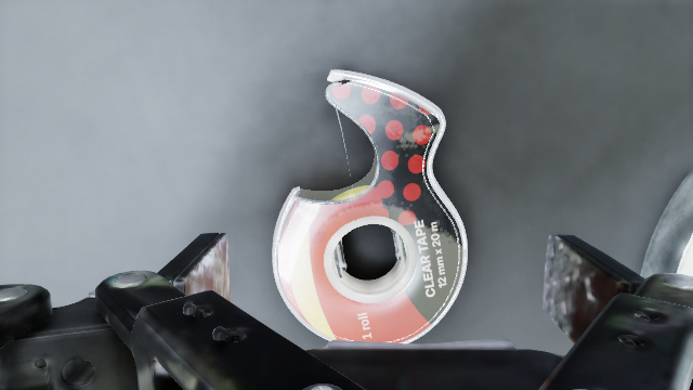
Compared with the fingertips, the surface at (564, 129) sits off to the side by sixty-five millimetres right.
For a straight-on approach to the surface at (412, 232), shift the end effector eleven millimetres right and two millimetres up.
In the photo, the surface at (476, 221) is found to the right of the gripper.
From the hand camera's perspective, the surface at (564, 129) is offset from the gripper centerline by thirty-four millimetres up.
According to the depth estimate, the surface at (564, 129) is one hundred seventy-nine millimetres from the camera.
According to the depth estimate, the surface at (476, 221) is one hundred eighty-five millimetres from the camera.
